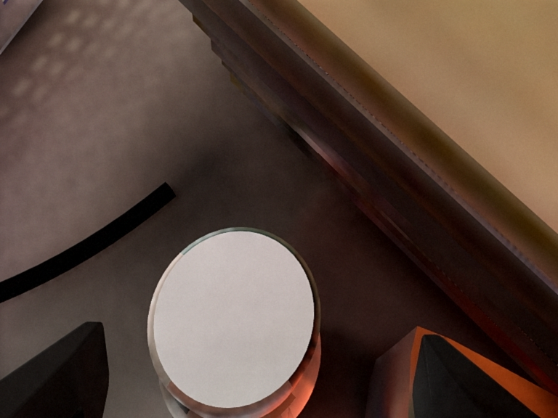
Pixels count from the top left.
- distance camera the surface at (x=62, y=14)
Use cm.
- about 22.4 cm
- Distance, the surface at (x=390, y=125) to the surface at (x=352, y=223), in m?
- about 0.136 m
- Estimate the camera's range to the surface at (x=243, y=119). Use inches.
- about 8.4 in
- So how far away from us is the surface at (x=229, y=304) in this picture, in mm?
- about 93 mm
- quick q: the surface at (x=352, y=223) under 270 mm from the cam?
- yes
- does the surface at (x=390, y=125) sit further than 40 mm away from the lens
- yes
